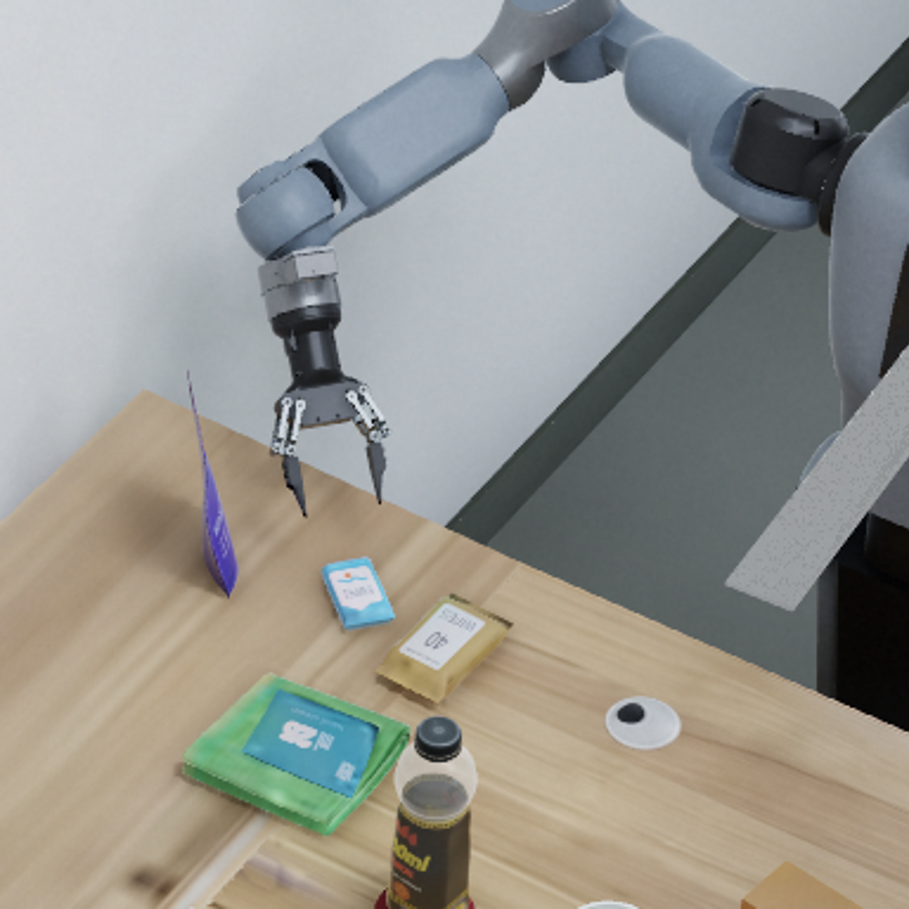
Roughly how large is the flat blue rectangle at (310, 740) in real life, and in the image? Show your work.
True span: about 11.1 cm
Edges: (260, 720), (366, 763)
Span in pixels = sqrt((366 - 260)^2 + (763 - 720)^2) = 114 px
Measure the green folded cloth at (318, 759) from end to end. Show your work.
True span: about 16.4 cm
Edges: (219, 717), (378, 785)
Span in pixels = sqrt((378 - 219)^2 + (785 - 717)^2) = 173 px
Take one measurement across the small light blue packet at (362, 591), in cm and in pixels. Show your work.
True span: about 5.2 cm
Edges: (334, 604), (381, 584)
Span in pixels = sqrt((381 - 334)^2 + (604 - 584)^2) = 51 px
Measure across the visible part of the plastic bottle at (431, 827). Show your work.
True span: about 6.7 cm
Edges: (395, 825), (470, 830)
Span in pixels = sqrt((470 - 395)^2 + (830 - 825)^2) = 75 px
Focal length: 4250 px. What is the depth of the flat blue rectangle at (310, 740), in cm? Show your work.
Depth = focal length * true span / span in pixels = 4250 * 11.1 / 114 = 413.8 cm
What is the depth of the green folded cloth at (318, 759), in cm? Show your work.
Depth = focal length * true span / span in pixels = 4250 * 16.4 / 173 = 402.9 cm
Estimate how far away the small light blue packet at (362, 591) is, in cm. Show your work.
Depth = focal length * true span / span in pixels = 4250 * 5.2 / 51 = 433.3 cm
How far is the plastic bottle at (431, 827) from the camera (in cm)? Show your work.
Depth = focal length * true span / span in pixels = 4250 * 6.7 / 75 = 379.7 cm
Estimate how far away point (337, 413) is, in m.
4.14
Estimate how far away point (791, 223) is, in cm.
397.1
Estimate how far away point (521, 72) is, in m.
4.20
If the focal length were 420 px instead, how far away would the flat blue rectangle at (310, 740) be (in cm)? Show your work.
Depth = focal length * true span / span in pixels = 420 * 11.1 / 114 = 40.9 cm
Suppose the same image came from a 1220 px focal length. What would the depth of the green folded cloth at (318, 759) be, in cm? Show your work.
Depth = focal length * true span / span in pixels = 1220 * 16.4 / 173 = 115.7 cm
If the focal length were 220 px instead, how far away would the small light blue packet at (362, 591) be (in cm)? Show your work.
Depth = focal length * true span / span in pixels = 220 * 5.2 / 51 = 22.4 cm
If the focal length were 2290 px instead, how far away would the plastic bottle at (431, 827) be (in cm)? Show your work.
Depth = focal length * true span / span in pixels = 2290 * 6.7 / 75 = 204.6 cm
